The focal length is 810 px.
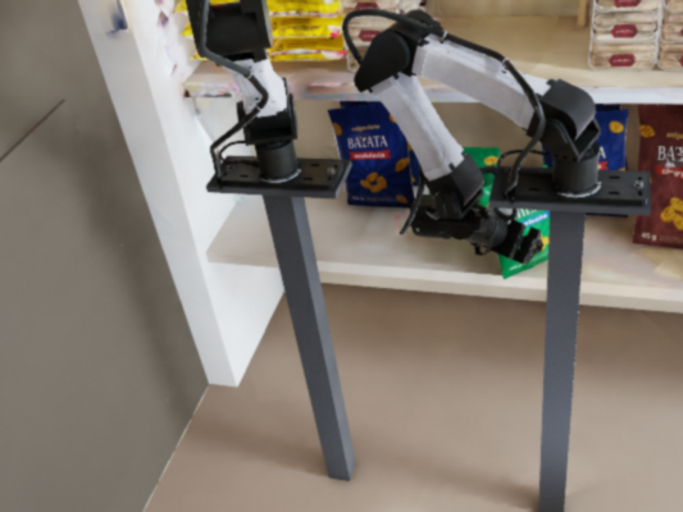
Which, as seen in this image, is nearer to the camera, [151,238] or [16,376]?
[16,376]

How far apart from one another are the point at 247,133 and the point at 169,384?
81.9cm

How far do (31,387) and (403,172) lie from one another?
34.68 inches

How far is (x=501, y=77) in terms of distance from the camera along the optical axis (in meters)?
1.131

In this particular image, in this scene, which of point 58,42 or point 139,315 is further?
point 139,315

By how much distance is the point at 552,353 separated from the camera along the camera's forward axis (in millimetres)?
1381

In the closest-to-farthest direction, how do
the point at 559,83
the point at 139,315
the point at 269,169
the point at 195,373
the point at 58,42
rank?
1. the point at 559,83
2. the point at 269,169
3. the point at 58,42
4. the point at 139,315
5. the point at 195,373

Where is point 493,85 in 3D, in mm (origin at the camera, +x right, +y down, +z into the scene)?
(214, -240, 1134)

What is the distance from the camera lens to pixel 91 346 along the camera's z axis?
1.552 meters

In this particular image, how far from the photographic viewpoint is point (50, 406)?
144.4 centimetres

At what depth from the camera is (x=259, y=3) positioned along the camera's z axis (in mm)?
962

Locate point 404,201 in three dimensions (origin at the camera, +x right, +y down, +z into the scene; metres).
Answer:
(0.142, -0.124, 1.834)

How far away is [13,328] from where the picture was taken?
52.52 inches

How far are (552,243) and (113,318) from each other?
88.0 centimetres

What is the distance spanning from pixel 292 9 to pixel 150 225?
1.844 feet

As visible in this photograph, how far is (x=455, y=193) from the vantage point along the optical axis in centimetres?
128.2

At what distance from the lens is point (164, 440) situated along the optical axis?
1.879 metres

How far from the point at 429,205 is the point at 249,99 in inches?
14.55

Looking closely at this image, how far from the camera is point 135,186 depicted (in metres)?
1.679

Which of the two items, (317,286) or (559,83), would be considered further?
(317,286)

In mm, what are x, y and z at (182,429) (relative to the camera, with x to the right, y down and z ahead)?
(-386, 422, 1961)

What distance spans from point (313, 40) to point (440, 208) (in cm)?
49.9

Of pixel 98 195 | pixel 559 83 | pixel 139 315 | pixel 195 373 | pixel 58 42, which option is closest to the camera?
pixel 559 83
